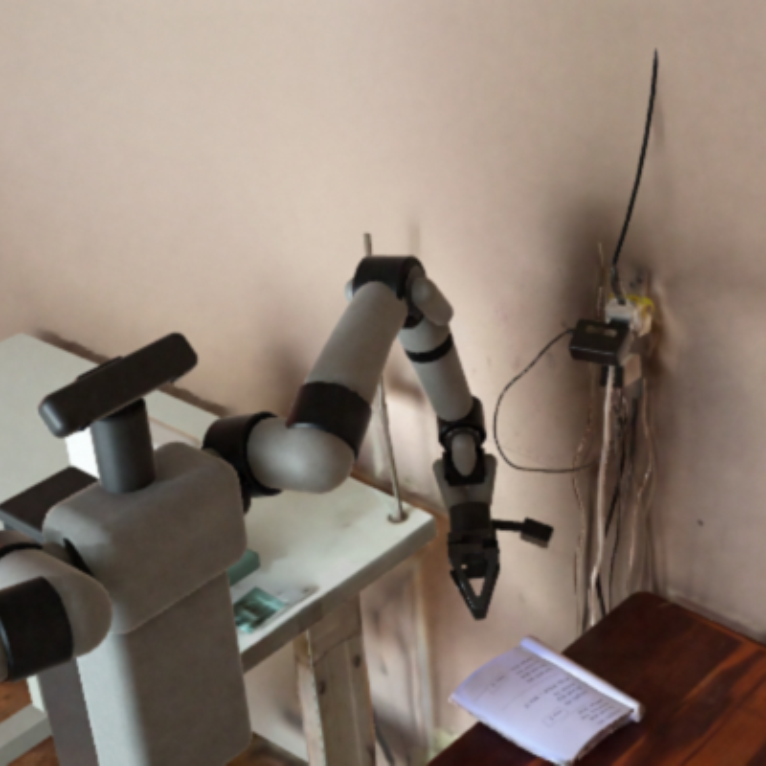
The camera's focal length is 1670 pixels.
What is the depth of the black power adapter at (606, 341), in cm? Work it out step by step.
Real size: about 7.6 cm
Endpoints: (571, 337), (629, 345)
Size in the image = sqrt((629 - 571)^2 + (345 - 337)^2) = 59 px
Depth = focal length * real size / size in the image = 1670 * 7.6 / 59 = 215.1 cm
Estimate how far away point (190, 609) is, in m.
1.84
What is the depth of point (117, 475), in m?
1.74
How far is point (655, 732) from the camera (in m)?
2.13
